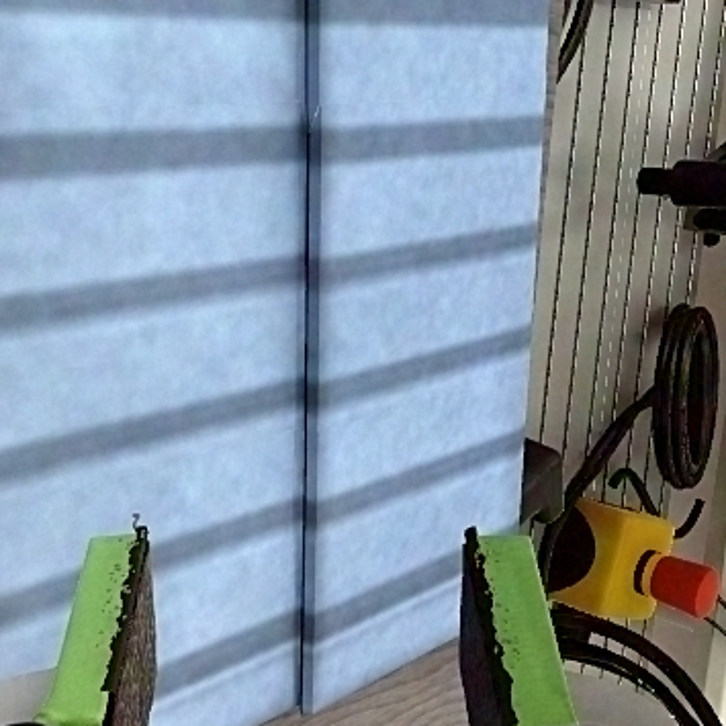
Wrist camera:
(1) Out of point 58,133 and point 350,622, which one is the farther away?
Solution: Measured from the camera, the farther of point 58,133 and point 350,622 is point 350,622.
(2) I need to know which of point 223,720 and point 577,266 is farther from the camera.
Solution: Of point 223,720 and point 577,266, the more distant from the viewpoint is point 577,266.
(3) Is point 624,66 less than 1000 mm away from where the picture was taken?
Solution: Yes
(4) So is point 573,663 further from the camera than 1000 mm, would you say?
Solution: No
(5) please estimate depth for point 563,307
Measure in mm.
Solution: The distance between the lens and point 563,307 is 755 mm.
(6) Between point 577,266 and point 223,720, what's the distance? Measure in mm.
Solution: A straight line from point 577,266 to point 223,720 would be 564 mm long.
